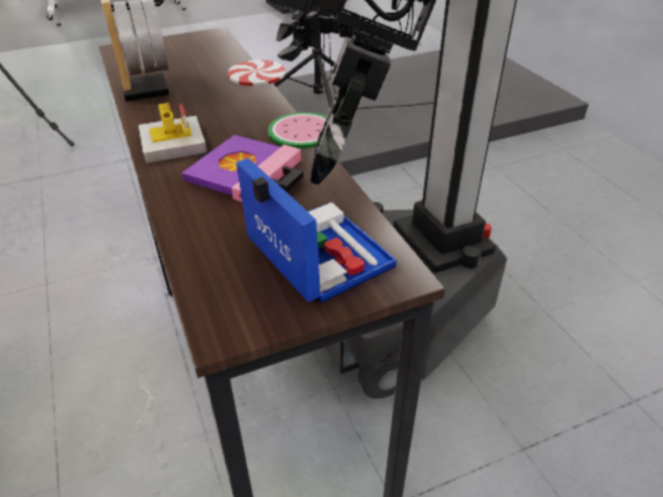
lens-to-stick at 324,221 distance: 837 mm
which nearer the wooden stand at 160,88 or the red bow at 341,252: the red bow
the ring at 120,10–the slipcase at 207,171 distance: 420 mm
distance the holder at 159,135 to the red bow at 341,252: 468 mm
